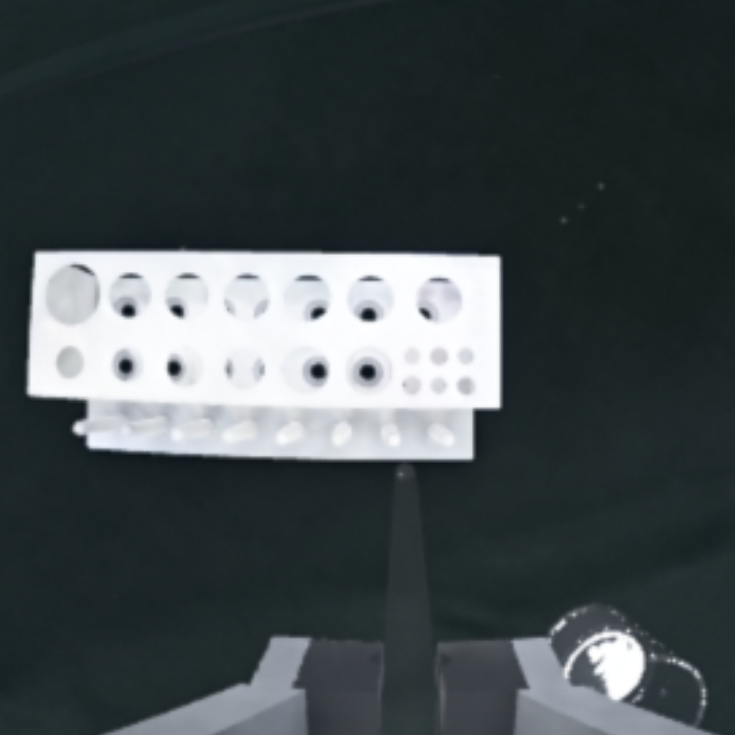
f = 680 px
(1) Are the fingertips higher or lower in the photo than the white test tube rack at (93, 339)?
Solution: lower
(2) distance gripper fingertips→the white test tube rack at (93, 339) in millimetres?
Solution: 262 mm
